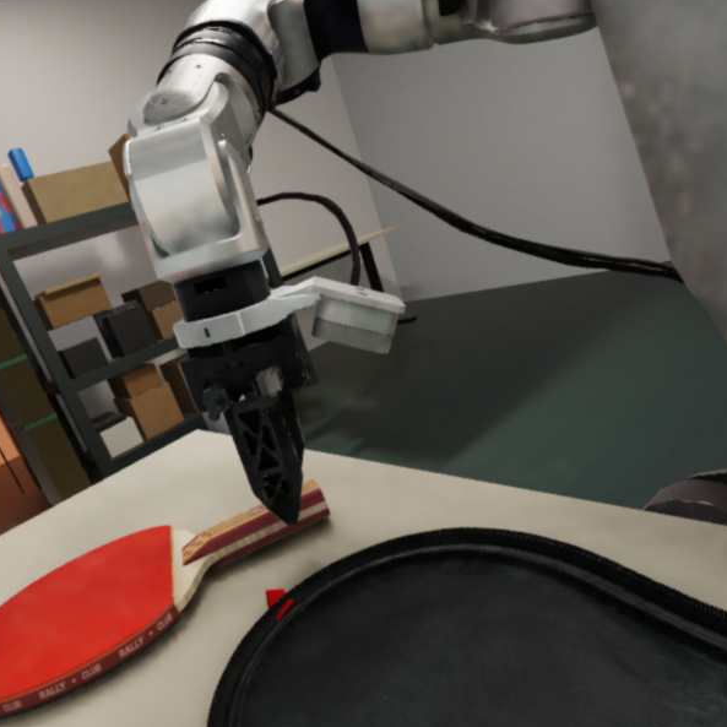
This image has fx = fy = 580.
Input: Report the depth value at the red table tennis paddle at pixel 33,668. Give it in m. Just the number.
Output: 0.290
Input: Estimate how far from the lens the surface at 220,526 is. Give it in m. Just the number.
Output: 0.373
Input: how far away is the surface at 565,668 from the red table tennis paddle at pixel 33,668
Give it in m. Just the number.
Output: 0.272
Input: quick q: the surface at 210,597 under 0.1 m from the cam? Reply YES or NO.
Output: NO
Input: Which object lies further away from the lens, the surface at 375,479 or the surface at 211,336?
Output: surface at 375,479
